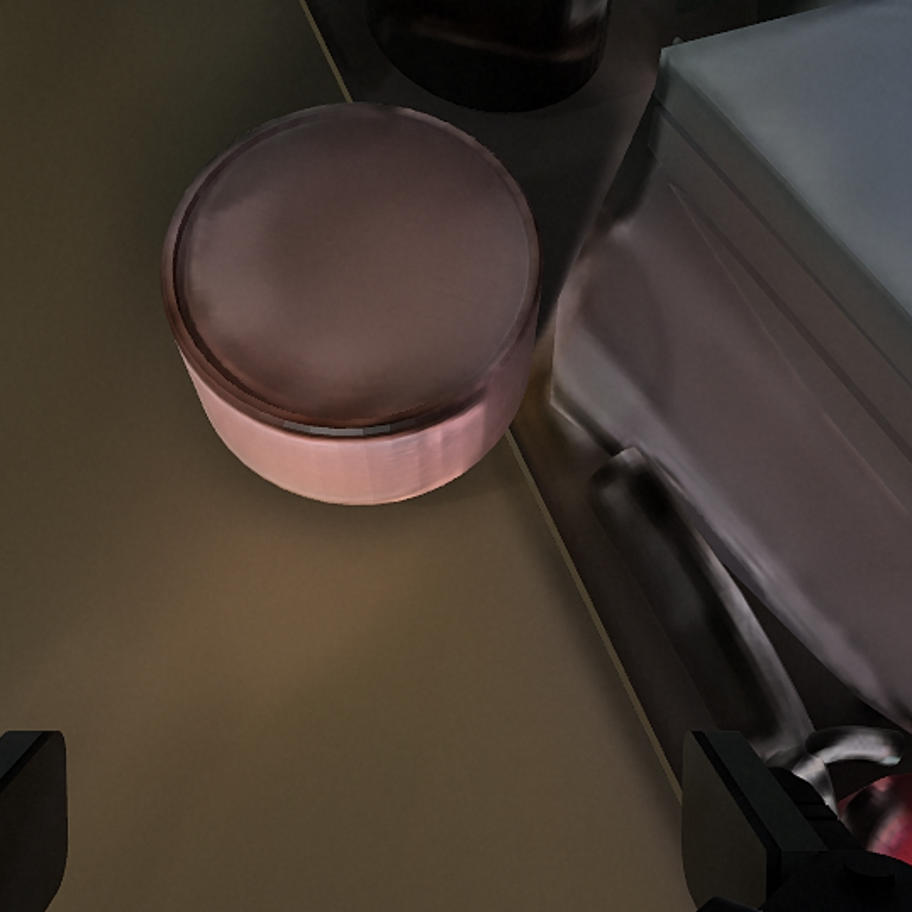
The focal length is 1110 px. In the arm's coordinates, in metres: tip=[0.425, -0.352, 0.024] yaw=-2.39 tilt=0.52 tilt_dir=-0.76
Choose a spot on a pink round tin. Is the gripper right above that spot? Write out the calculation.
Pink round tin: pixel (329, 485)
Spot straight below the gripper: (406, 826)
Offset right in the picture ~ -0.017 m
Offset up in the picture ~ 0.072 m
Picture right, in the arm's axes = (cos(yaw), sin(yaw)) = (cos(-2.39), sin(-2.39)) = (-0.731, -0.683)
Picture up, in the arm's axes = (-sin(yaw), cos(yaw)) = (0.683, -0.731)
Move = offset right * picture right + offset up * picture up = -0.017 * (-0.731, -0.683) + 0.072 * (0.683, -0.731) = (0.062, -0.041) m
New position = tip + move = (0.425, -0.352) + (0.062, -0.041) = (0.487, -0.393) m
Distance to move = sqrt(0.062**2 + (-0.041)**2) = 0.074 m
Lined up (within 0.02 m)? 0.074 >= 0.02, so no
